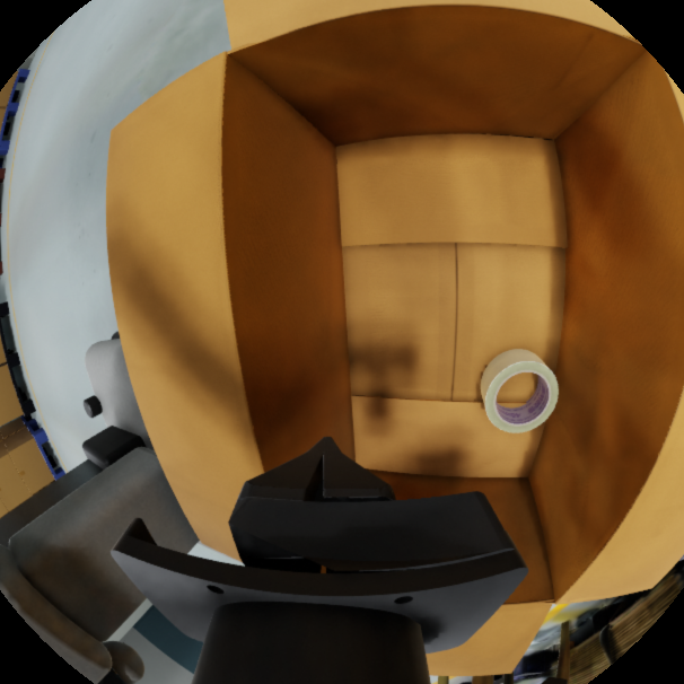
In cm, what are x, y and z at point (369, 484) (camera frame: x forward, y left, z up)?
(7.5, -0.8, -4.0)

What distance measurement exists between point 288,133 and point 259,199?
97mm

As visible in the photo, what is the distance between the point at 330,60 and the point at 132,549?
298 mm

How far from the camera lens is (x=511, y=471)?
15.85 inches

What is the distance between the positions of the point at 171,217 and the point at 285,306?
12.3 centimetres

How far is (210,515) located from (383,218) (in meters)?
0.430

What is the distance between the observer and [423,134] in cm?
31.3

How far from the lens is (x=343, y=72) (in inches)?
6.86

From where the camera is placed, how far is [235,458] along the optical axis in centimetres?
22.2

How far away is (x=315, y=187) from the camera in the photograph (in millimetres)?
298

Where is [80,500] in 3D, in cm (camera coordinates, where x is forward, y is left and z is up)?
(21.5, 32.0, -19.5)

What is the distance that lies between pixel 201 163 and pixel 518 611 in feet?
1.742

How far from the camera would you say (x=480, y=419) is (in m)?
0.394

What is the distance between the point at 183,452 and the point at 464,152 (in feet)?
1.586

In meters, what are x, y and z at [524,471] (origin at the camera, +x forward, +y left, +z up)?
(0.395, -0.311, -0.221)

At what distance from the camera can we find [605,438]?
193 millimetres

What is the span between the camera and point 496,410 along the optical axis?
33.7cm

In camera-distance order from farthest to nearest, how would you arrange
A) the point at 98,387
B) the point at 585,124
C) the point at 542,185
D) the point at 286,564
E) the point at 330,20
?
the point at 98,387, the point at 542,185, the point at 585,124, the point at 330,20, the point at 286,564

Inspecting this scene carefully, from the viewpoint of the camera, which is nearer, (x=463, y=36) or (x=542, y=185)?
(x=463, y=36)

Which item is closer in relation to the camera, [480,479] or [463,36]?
[463,36]

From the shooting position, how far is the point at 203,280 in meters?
0.180

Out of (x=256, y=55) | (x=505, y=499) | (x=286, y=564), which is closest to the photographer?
(x=286, y=564)

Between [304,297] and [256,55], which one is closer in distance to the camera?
[256,55]
